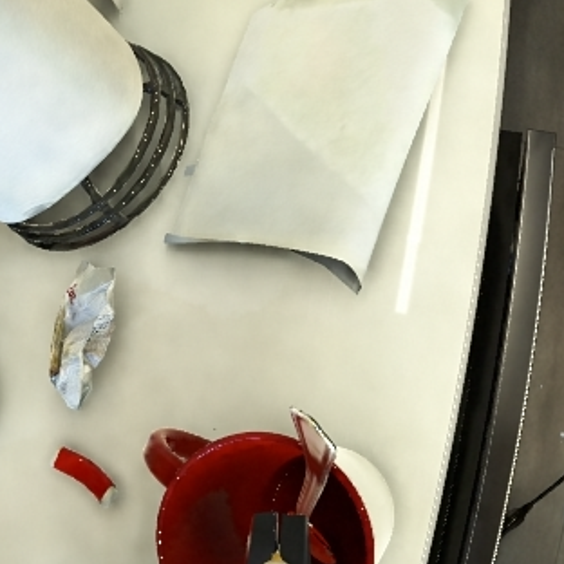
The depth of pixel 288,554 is 13.4 cm.
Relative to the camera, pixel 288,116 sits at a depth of 37.1 cm.
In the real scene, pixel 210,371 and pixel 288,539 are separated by 21.8 cm, point to point.
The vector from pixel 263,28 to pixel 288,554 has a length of 36.1 cm.
